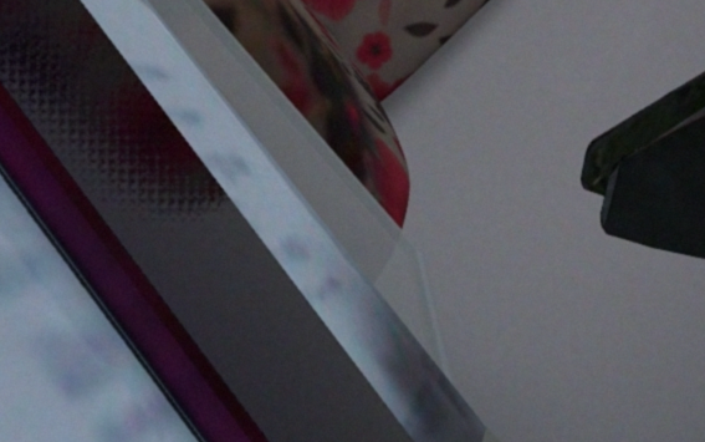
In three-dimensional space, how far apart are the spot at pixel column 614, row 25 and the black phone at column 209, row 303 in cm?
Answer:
roughly 152.5 cm
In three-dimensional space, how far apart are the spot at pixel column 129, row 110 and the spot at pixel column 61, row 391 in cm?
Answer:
roughly 10.0 cm
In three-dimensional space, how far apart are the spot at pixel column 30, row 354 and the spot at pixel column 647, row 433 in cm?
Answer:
roughly 185.8 cm
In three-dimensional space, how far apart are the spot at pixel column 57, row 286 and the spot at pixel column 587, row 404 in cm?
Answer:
roughly 177.0 cm
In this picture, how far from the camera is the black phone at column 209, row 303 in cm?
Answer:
roughly 20.5 cm
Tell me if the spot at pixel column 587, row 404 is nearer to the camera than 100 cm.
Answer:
no
